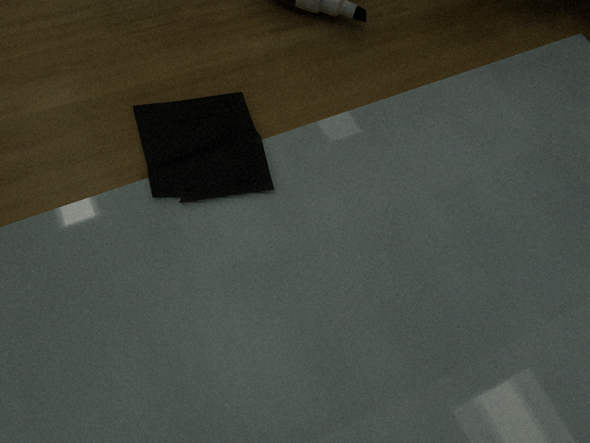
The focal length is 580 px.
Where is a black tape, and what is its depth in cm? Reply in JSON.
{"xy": [196, 134], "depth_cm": 24.8}
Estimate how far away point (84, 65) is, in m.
0.258
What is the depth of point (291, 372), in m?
0.206
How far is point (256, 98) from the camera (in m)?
0.264
